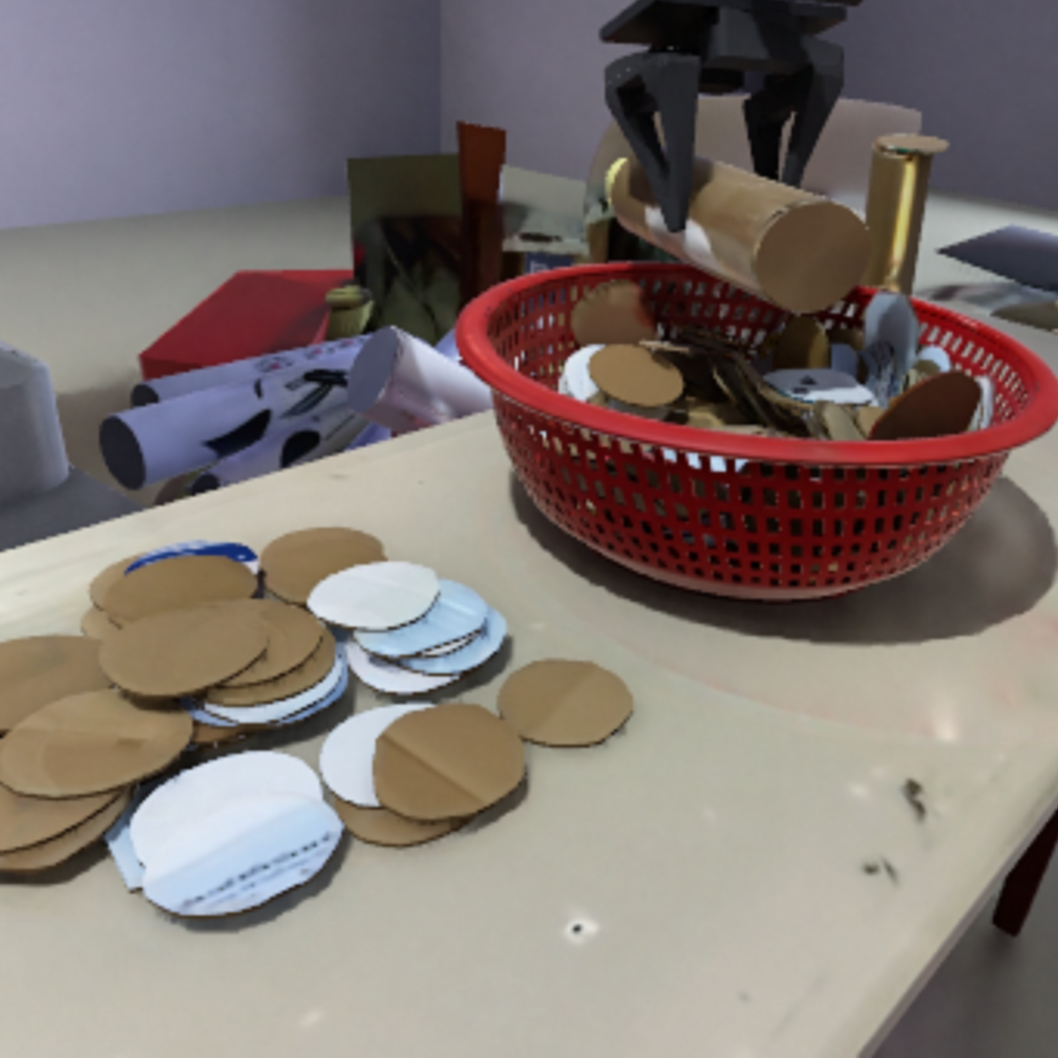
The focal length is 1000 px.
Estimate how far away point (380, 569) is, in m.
0.424
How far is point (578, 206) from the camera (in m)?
1.887
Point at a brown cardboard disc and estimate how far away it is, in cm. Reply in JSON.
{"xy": [76, 845], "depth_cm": 29.2}
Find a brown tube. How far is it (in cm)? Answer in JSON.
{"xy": [752, 249], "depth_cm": 43.4}
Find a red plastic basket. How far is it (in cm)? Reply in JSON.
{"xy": [494, 367], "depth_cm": 42.4}
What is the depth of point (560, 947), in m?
0.286
